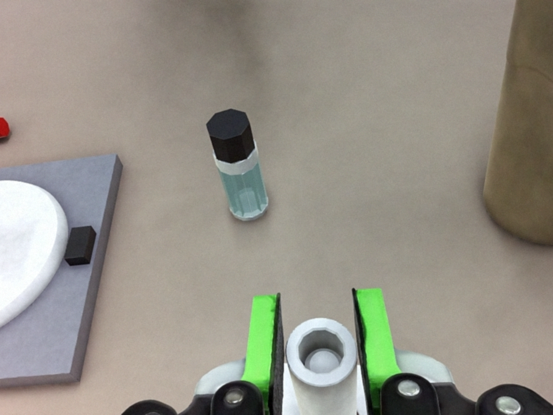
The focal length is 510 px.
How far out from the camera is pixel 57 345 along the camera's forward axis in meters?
0.29

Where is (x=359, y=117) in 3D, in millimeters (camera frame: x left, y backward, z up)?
(-63, -392, 68)

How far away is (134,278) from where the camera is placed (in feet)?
1.07

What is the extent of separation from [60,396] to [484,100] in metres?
0.35

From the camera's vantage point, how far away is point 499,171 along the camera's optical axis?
289 mm

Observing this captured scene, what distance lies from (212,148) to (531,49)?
0.23 m

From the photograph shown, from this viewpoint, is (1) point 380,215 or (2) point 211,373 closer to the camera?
(2) point 211,373

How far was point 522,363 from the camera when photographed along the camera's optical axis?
265 mm

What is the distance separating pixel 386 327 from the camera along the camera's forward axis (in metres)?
0.14

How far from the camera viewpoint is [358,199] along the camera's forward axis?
34.4cm

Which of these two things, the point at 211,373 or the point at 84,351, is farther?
the point at 84,351

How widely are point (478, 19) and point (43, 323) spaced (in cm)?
41.7

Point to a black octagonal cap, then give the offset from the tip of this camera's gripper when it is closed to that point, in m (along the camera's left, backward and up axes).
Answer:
[226, 131], offset (0.041, -0.128, 0.079)

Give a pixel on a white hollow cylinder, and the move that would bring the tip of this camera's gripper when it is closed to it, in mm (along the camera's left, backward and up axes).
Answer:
(326, 393), offset (-2, 4, -20)

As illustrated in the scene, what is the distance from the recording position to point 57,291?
0.31m

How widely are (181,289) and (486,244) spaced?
18.7cm

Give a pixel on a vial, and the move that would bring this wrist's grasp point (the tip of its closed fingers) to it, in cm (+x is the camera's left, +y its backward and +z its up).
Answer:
[237, 178], offset (3.7, -15.1, 5.3)

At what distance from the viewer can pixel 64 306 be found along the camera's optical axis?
0.30 m

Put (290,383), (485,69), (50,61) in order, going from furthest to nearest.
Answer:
(50,61)
(485,69)
(290,383)

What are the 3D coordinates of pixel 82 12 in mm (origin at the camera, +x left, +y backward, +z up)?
(211, -550, 211)
